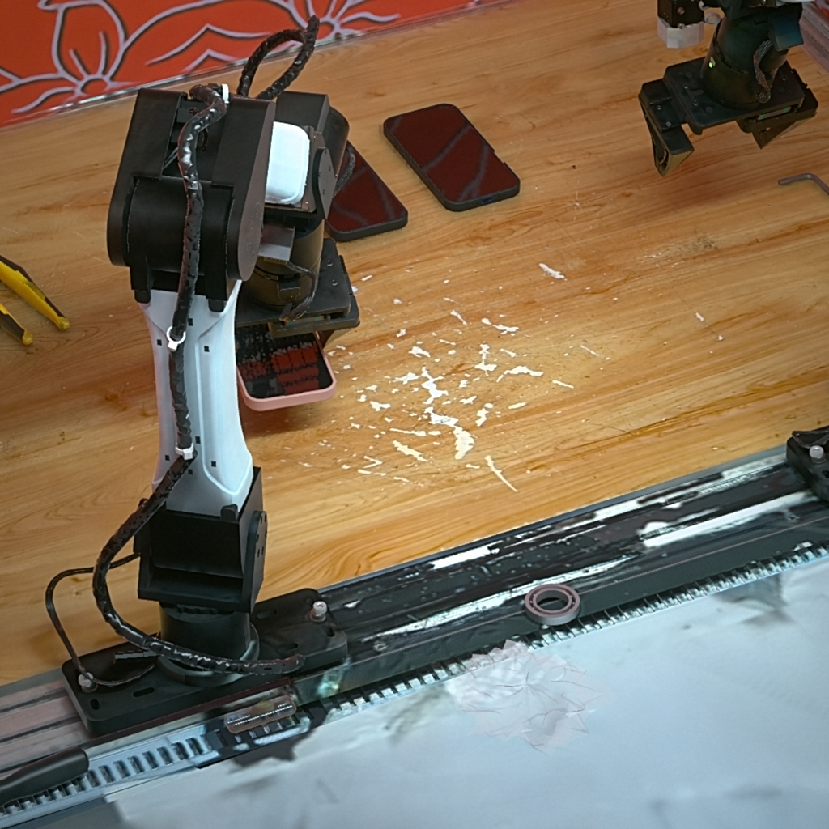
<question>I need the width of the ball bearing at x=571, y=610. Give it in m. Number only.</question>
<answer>0.04</answer>
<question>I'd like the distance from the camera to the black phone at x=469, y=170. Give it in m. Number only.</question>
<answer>2.84</answer>
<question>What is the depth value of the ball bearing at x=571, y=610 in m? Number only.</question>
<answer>2.37</answer>
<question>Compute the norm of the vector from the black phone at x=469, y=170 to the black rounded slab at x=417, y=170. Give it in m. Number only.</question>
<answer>0.05</answer>
